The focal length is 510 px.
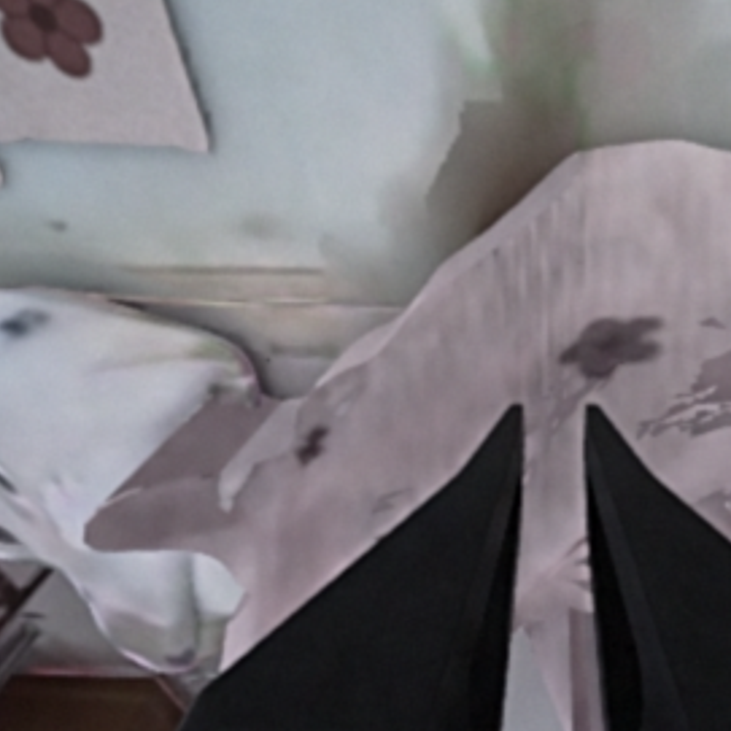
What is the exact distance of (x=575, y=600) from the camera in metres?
0.263

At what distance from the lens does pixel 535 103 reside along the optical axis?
0.434 ft

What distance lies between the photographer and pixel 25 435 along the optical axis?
22.3cm

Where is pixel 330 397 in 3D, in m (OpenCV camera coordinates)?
(-0.004, 0.007, 0.190)

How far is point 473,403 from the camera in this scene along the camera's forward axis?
0.179m

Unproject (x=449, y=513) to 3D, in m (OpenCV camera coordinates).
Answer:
(0.013, 0.018, 0.070)

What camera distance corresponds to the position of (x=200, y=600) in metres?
0.296

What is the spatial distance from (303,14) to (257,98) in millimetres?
30

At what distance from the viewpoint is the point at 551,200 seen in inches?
4.40

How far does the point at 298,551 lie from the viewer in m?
0.246

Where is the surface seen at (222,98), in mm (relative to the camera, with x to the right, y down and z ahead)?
(-37, -84, 166)

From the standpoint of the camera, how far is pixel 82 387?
8.49 inches

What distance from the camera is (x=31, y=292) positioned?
0.217 metres

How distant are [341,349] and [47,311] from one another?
9.1cm

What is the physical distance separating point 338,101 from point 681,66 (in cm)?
10.2
